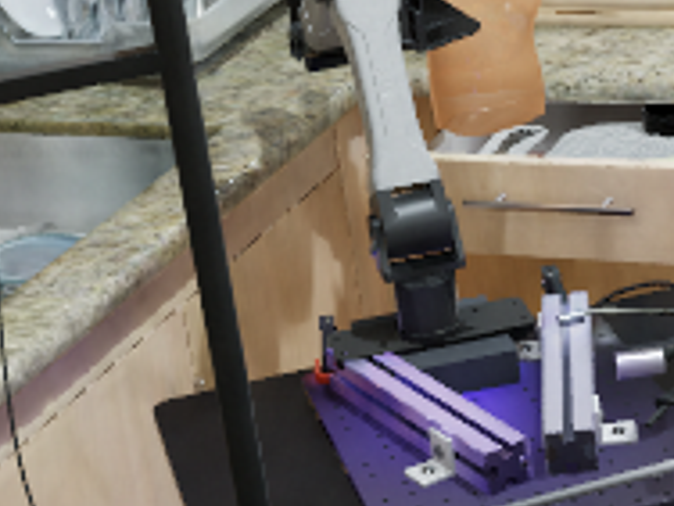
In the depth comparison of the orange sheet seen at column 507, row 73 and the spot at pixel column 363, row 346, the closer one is the spot at pixel column 363, row 346.
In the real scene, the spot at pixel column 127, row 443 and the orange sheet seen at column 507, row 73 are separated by 0.61 m, point to point.
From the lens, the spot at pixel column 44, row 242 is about 2.82 m away.
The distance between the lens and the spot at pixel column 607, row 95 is 2.79 m.
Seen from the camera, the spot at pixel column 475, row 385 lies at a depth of 2.30 m.
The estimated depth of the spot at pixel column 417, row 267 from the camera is 2.31 m.
